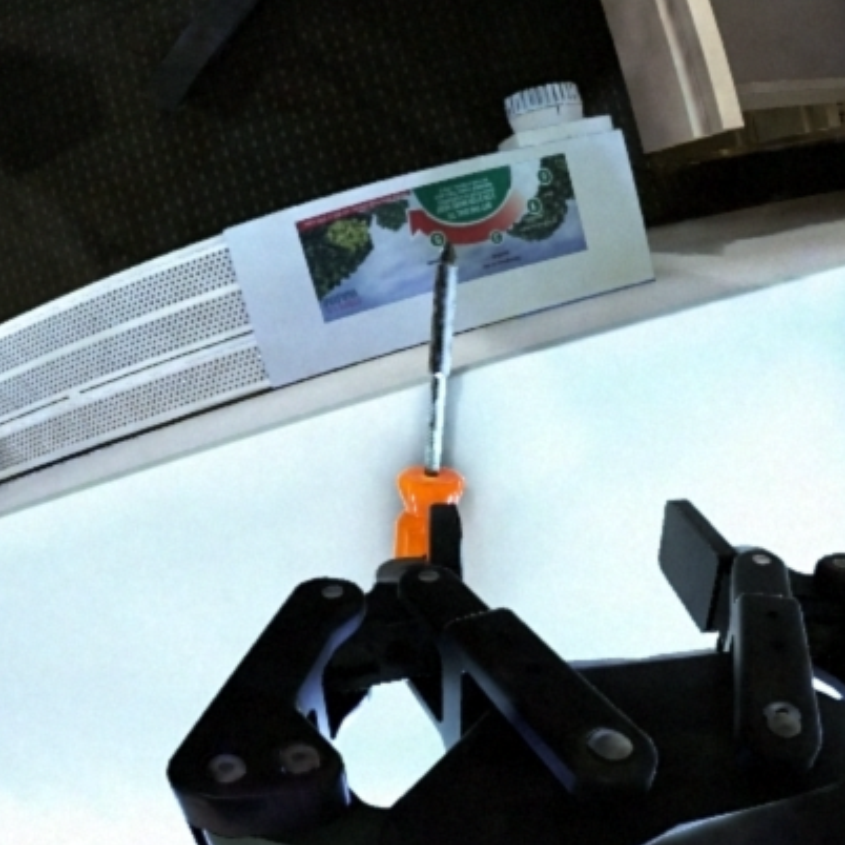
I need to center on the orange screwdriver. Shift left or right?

Left

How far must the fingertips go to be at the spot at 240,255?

33.1 cm

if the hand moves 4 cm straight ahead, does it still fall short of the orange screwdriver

Yes

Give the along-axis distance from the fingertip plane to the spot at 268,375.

27.4 cm

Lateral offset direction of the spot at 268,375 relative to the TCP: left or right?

Left

